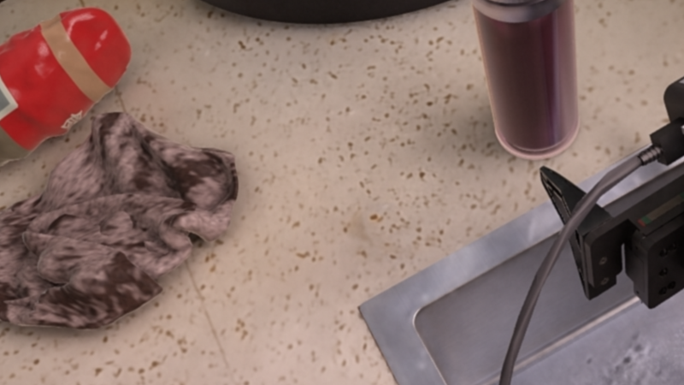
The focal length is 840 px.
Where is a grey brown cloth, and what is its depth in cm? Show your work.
Position in the image: (56, 266)
Edges: (2, 320), (191, 146)
Span in the image = √((191 − 2)² + (320 − 146)²) = 257 px
Physical span ≈ 18.0 cm
Depth = focal length × physical span / span in the image = 840 × 18.0 / 257 = 58.8 cm
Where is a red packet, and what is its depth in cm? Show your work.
Position in the image: (58, 62)
Edges: (15, 34), (71, 126)
Span in the image = √((71 − 15)² + (126 − 34)²) = 108 px
Physical span ≈ 8.3 cm
Depth = focal length × physical span / span in the image = 840 × 8.3 / 108 = 64.6 cm
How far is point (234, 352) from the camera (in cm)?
56.6
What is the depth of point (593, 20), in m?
0.648
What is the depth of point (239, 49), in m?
0.704
